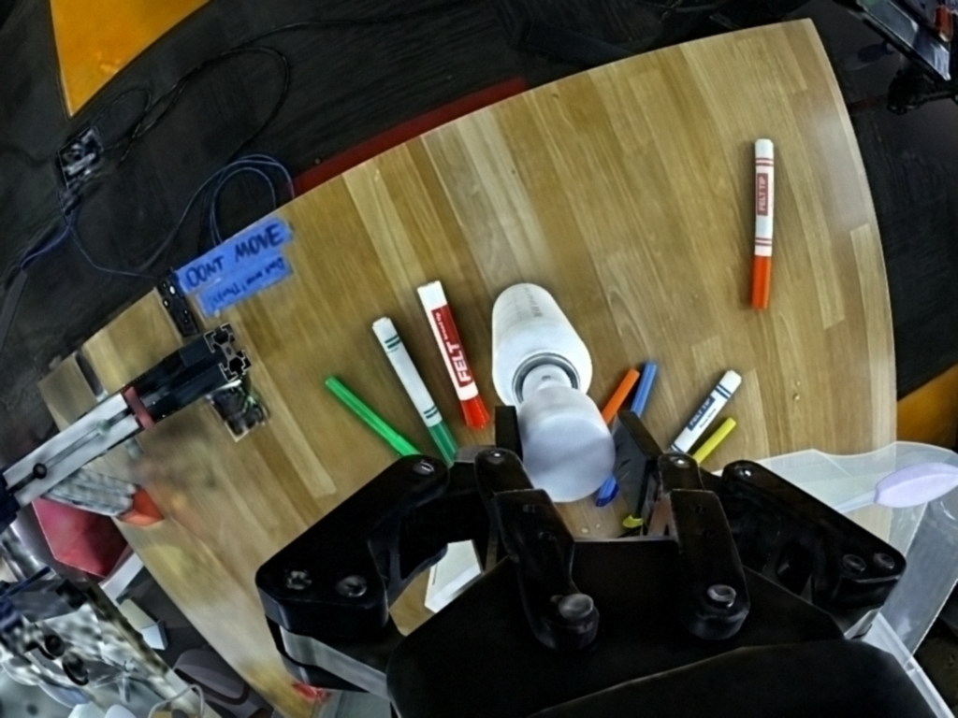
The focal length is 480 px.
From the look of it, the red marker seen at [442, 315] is 13.8 in from the camera.
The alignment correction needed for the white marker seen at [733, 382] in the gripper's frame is 6.9 in right and 2.0 in down.
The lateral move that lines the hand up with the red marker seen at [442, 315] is 2.4 in left.
